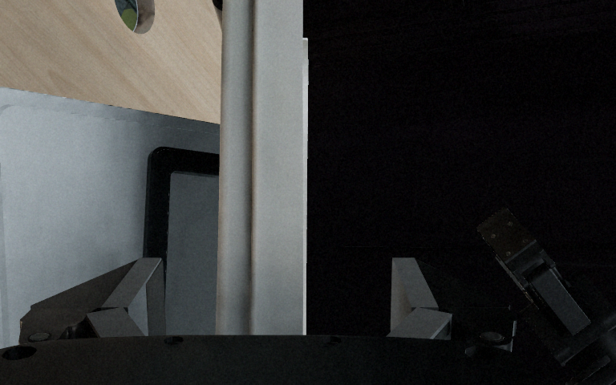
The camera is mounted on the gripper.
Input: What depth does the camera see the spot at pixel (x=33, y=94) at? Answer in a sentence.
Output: It's 23.2 cm away.
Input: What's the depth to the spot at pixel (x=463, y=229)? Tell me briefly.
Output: Roughly 165.3 cm from the viewpoint.
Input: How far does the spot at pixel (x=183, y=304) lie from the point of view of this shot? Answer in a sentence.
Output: That's 30.3 cm.
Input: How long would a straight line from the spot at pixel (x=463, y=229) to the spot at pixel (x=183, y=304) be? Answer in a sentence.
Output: It's about 141.5 cm.
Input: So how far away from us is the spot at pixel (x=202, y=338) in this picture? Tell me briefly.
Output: About 10.7 cm.
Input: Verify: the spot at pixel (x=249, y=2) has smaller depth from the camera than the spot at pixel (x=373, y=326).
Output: yes
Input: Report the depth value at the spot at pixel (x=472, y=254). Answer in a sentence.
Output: The depth is 163.9 cm.
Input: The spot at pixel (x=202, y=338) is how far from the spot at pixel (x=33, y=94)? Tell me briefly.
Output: roughly 15.6 cm
